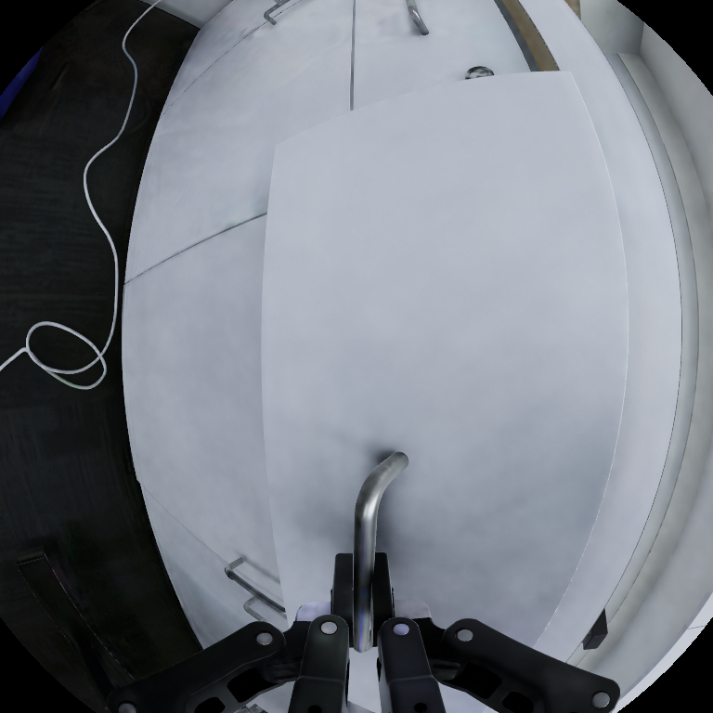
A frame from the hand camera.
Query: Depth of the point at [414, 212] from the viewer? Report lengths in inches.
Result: ~4.1 inches
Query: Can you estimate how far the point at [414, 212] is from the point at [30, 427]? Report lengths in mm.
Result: ~776 millimetres
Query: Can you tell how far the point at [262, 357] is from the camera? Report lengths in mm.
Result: ~149 millimetres
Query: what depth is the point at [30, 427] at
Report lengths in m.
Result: ~0.358 metres
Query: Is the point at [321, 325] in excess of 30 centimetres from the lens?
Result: nope
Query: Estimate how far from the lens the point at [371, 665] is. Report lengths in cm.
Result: ~12.5 centimetres
